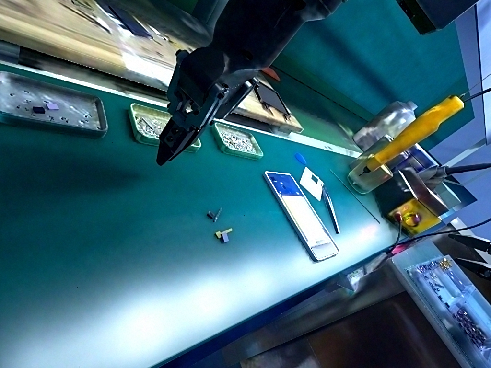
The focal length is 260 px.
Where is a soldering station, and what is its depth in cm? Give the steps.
Position in the image: (398, 190)
Endpoints: (389, 220), (416, 197)
Apparent size = sqrt((416 - 389)**2 + (220 - 197)**2) = 35 px
Real size ~ 9.1 cm
Depth = focal length * real size / apparent size = 260 * 9.1 / 35 = 67.6 cm
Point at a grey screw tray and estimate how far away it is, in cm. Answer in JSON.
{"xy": [28, 94], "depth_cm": 25.4}
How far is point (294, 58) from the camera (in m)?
1.637
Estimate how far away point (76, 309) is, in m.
0.172
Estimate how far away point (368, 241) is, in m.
0.535
